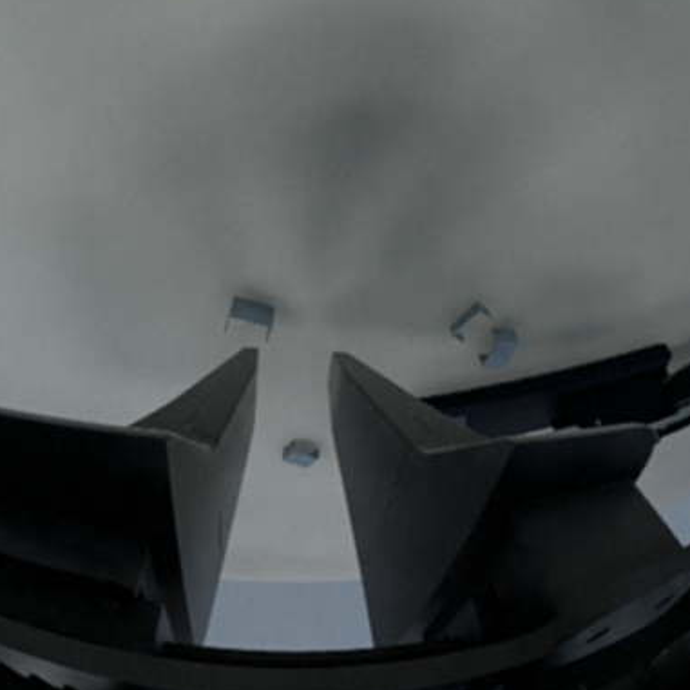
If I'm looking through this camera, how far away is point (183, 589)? Approx. 4.5 centimeters.
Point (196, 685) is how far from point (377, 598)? Approx. 5.4 centimeters.
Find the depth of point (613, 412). Approx. 13.5 centimeters.
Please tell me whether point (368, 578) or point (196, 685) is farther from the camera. Point (368, 578).
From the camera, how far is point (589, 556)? Approx. 3.7 centimeters.
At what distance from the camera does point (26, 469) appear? Approx. 3.3 centimeters.
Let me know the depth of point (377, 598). Approx. 7.0 centimeters.
